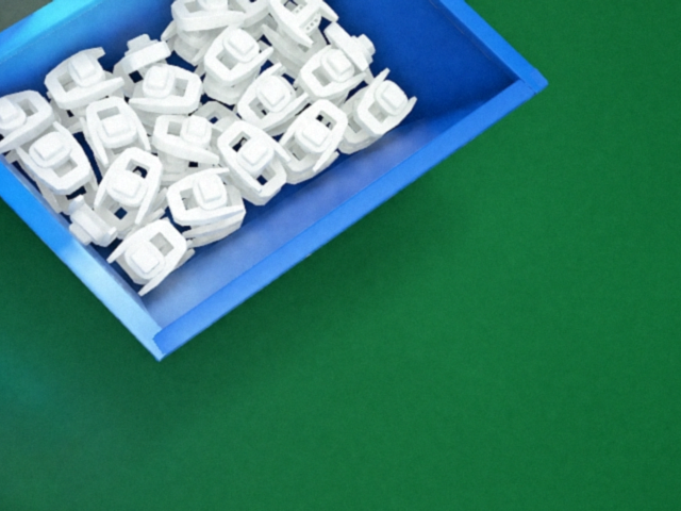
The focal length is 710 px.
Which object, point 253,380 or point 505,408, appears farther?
point 505,408

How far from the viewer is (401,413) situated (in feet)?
1.101

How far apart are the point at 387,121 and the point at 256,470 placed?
0.560 feet

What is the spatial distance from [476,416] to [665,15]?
0.272m

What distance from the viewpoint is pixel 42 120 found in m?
0.297

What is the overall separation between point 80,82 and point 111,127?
1.04 inches

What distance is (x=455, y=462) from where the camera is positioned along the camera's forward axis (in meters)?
0.335

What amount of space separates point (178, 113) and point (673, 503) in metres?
0.302

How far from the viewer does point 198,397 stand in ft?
1.043

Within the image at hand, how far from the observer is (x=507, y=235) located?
372 millimetres

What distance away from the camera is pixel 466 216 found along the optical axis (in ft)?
1.213

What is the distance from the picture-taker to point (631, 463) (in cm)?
35.3

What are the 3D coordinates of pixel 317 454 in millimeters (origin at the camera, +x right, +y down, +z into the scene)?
(-10, 91, 323)

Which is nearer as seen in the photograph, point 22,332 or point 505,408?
point 22,332

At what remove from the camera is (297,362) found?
0.331 m

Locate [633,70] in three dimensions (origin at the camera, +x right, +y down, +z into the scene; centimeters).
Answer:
(17.0, -10.7, 41.6)

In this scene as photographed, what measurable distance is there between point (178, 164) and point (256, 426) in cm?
12.3

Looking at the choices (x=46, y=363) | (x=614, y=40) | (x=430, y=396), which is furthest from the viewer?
(x=614, y=40)

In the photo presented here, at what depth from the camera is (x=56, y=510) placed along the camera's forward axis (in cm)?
29.4

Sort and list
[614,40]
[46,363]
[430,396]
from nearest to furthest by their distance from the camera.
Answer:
[46,363]
[430,396]
[614,40]

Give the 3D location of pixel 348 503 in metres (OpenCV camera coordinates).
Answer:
(0.004, 0.112, 0.320)

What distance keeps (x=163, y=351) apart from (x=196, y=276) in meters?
0.049
